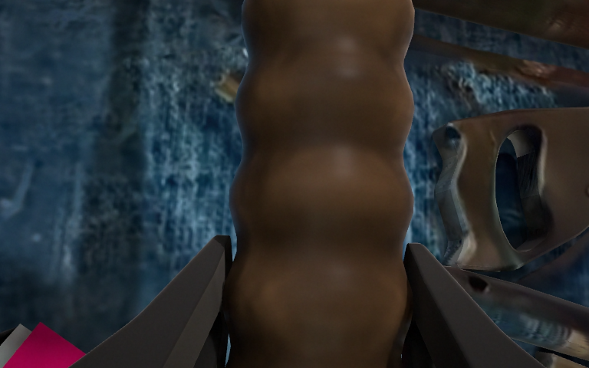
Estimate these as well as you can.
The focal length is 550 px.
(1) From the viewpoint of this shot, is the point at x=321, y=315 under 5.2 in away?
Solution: yep
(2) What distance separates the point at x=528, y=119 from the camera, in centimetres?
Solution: 35.1 cm
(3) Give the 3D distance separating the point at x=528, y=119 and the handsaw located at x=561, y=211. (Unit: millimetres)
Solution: 62 mm
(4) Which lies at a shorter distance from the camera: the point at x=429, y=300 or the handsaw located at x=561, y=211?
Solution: the point at x=429, y=300
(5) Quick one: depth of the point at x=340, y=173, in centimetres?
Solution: 8.9 cm
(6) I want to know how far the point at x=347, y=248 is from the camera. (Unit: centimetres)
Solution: 8.9 cm
